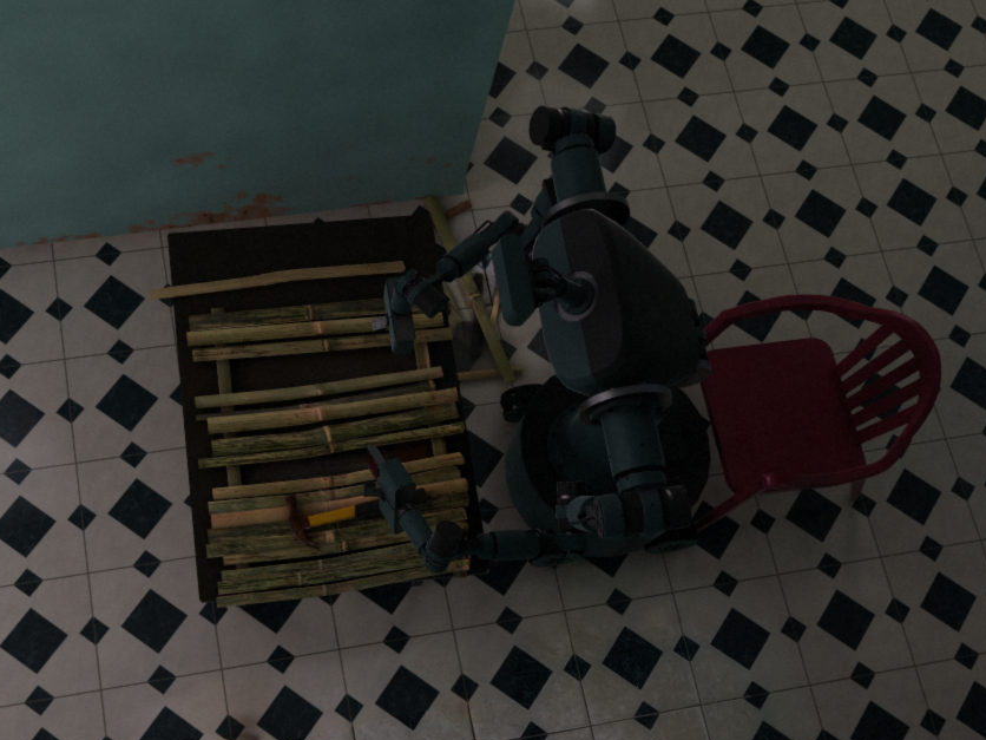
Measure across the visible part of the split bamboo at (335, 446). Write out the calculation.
Real size ≈ 55.6 cm
Edge pixels: (198, 459), (444, 437)
Size in the image = √((444 - 198)² + (459 - 437)²) = 247 px
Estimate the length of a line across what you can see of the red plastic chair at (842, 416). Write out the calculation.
Real size ≈ 51.3 cm
Edge pixels: (707, 410), (924, 421)
Size in the image = √((924 - 707)² + (421 - 410)²) = 217 px
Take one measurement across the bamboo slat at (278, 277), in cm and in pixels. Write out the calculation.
Real size ≈ 60.4 cm
Edge pixels: (148, 292), (403, 264)
Size in the image = √((403 - 148)² + (292 - 264)²) = 257 px
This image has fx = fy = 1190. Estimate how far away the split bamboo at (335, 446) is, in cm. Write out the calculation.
Distance = focal length · real size / size in the image = 1190 · 55.6 / 247 = 267.9 cm
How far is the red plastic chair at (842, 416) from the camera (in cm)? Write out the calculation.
Distance = focal length · real size / size in the image = 1190 · 51.3 / 217 = 281.3 cm
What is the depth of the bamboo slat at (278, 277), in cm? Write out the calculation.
Distance = focal length · real size / size in the image = 1190 · 60.4 / 257 = 279.7 cm
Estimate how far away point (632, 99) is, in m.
3.68
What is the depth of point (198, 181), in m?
3.20
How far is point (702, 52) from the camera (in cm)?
376.4
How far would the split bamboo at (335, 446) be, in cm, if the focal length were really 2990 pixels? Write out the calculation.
Distance = focal length · real size / size in the image = 2990 · 55.6 / 247 = 673.1 cm
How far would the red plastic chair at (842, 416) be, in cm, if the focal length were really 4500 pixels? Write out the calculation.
Distance = focal length · real size / size in the image = 4500 · 51.3 / 217 = 1063.8 cm
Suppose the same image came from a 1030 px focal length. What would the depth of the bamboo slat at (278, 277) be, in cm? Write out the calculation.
Distance = focal length · real size / size in the image = 1030 · 60.4 / 257 = 242.1 cm
